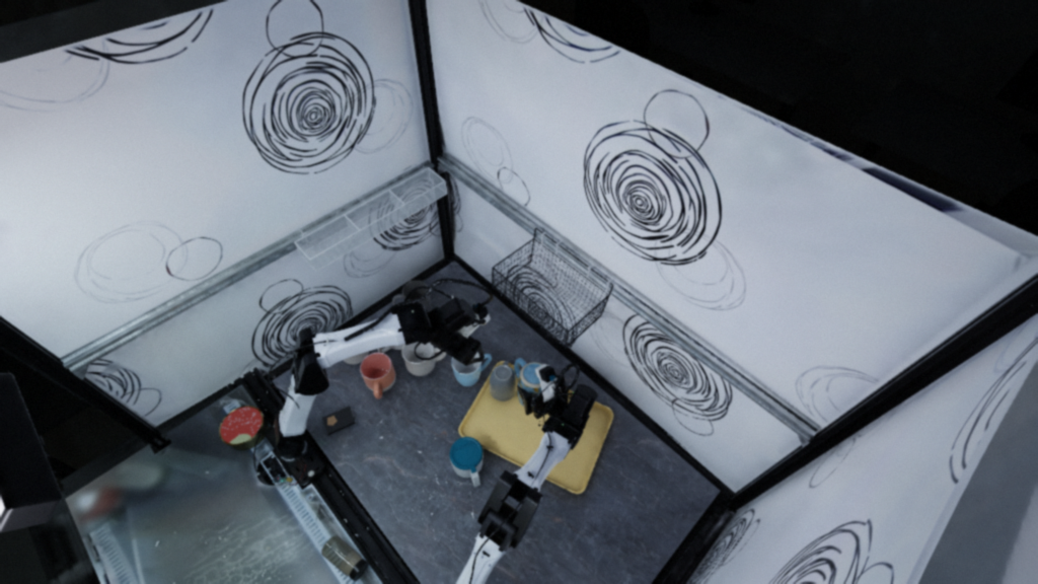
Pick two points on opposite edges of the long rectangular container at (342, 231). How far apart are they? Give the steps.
True size ≈ 45.1 cm
Opposite edges: (303, 257), (443, 179)
Size in pixels = sqrt((443 - 303)^2 + (257 - 179)^2) = 160 px
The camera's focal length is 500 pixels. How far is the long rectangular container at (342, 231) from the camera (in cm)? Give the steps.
Distance = focal length * true size / size in pixels = 500 * 45.1 / 160 = 140.9 cm
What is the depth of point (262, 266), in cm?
126.2
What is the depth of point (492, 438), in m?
1.39
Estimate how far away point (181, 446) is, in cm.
134.4
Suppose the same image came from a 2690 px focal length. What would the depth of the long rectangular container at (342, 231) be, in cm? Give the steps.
Distance = focal length * true size / size in pixels = 2690 * 45.1 / 160 = 758.2 cm
